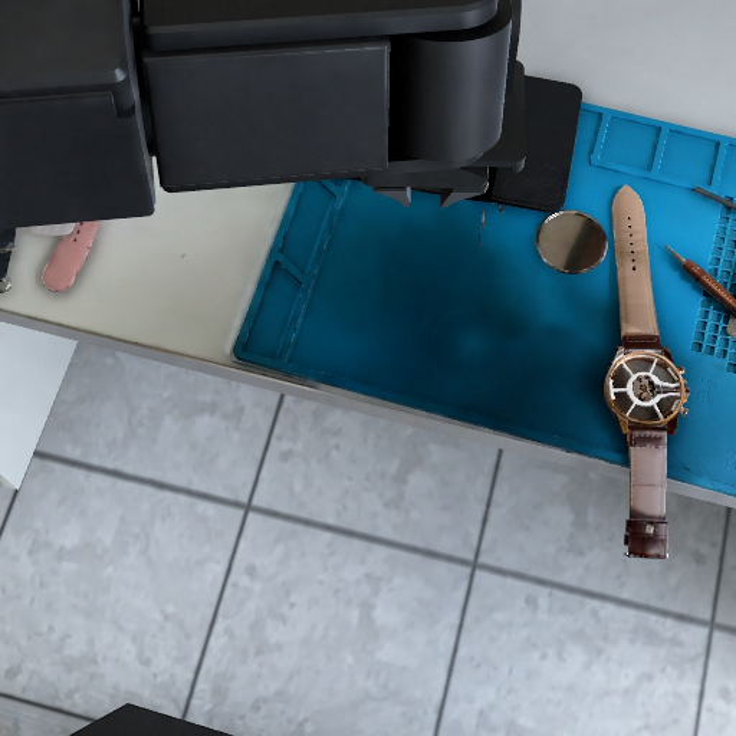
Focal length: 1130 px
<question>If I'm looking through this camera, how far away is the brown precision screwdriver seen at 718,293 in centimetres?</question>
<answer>72.9</answer>
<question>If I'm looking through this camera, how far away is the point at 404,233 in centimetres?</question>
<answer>75.9</answer>
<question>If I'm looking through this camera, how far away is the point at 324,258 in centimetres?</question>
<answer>75.3</answer>
